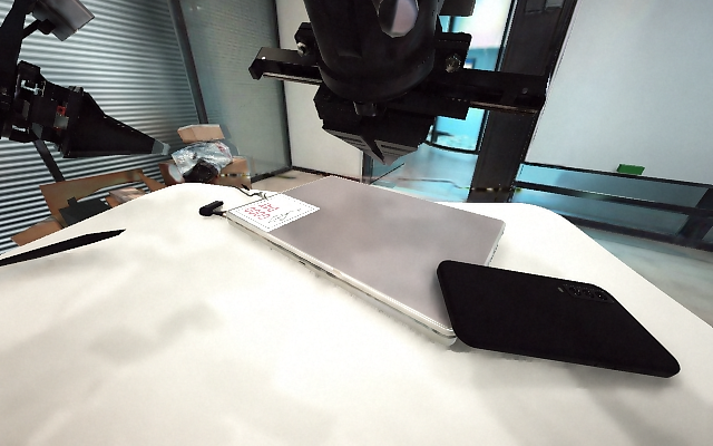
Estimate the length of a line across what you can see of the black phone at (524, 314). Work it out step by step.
Physical size ≈ 16.3 cm
Edge pixels: (444, 301), (652, 335)
Size in pixels = sqrt((652 - 444)^2 + (335 - 301)^2) = 211 px
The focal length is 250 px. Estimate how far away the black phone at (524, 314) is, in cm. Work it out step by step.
Depth = focal length * physical size / size in pixels = 250 * 16.3 / 211 = 19.3 cm
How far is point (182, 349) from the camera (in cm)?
18.5
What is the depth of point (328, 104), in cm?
14.6
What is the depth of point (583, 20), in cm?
130.3
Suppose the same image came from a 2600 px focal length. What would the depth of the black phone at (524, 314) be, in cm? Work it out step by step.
Depth = focal length * physical size / size in pixels = 2600 * 16.3 / 211 = 200.9 cm
